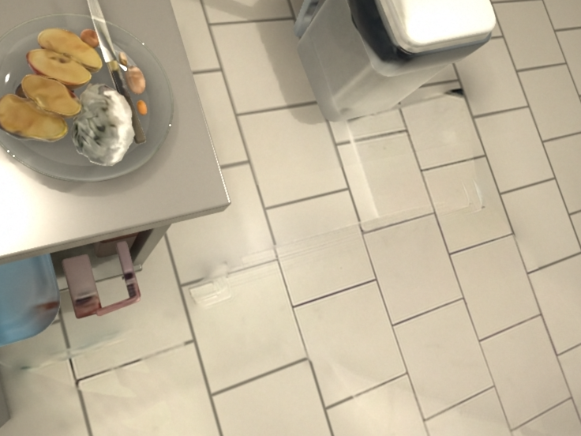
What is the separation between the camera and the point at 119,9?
73.8 centimetres

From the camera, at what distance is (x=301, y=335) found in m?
1.66

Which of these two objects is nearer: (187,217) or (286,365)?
(187,217)

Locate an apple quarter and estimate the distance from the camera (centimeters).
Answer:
[55, 39], 65.0 centimeters

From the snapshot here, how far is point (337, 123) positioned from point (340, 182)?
0.690 ft

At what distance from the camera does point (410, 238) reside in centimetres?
188.6

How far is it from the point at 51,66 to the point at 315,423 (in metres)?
1.29

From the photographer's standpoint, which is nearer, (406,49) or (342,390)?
(406,49)

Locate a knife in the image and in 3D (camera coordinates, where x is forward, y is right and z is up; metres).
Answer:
[113,68], at (0.685, -0.219, 0.185)

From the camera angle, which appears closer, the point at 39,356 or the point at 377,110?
the point at 39,356

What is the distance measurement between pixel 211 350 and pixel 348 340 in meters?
0.43

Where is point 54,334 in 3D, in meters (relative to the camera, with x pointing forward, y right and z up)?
(1.413, -0.604, -0.299)

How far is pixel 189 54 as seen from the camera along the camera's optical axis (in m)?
1.74

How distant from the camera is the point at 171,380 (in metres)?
1.49

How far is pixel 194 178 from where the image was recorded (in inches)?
28.30

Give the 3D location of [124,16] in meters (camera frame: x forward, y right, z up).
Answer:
(0.738, -0.221, 0.268)

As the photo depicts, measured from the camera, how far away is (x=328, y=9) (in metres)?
1.66

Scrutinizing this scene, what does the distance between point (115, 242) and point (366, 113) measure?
3.557 feet

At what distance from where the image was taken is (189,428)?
1.48m
